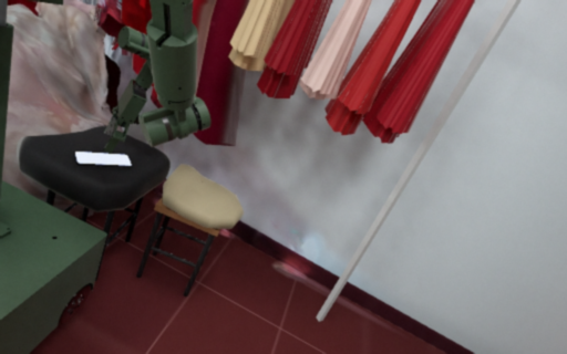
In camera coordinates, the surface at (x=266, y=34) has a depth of 1016 mm.
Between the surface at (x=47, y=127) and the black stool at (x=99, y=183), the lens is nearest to the black stool at (x=99, y=183).
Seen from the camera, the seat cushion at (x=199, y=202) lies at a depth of 1141 mm.
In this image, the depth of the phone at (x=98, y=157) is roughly 1068 mm.
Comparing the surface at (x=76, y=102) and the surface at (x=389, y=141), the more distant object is the surface at (x=76, y=102).
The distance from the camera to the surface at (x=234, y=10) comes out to 1169 mm.
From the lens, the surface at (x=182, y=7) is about 464 mm away.
